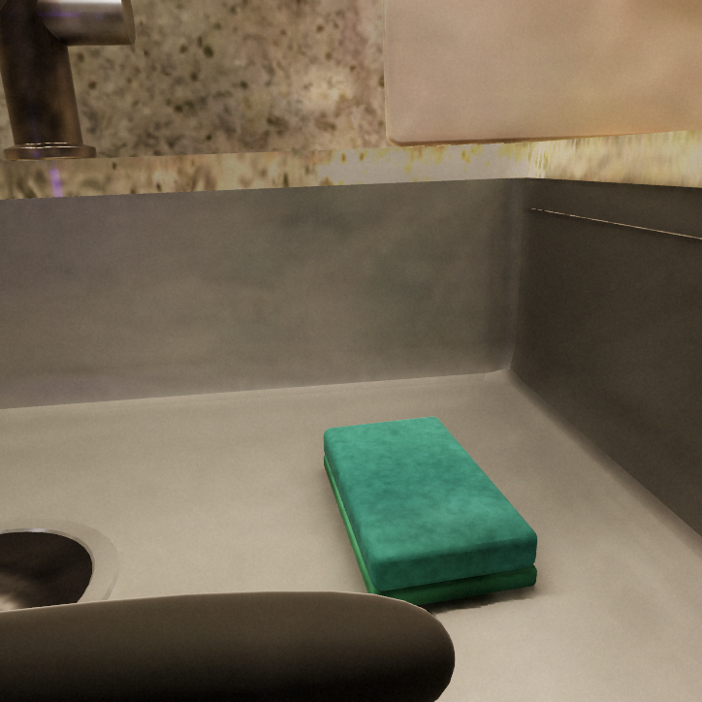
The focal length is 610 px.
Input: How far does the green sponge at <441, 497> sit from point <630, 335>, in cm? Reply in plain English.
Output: roughly 12.2 centimeters
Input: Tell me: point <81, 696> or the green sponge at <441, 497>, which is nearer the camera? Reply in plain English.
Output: The nearer one is point <81, 696>.
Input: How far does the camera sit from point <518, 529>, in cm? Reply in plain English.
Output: Looks like 20.6 centimeters.
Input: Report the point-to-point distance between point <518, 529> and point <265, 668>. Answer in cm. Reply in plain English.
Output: Best guess: 14.0 centimeters.
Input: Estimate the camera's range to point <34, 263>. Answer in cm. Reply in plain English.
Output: Looks like 35.1 centimeters.
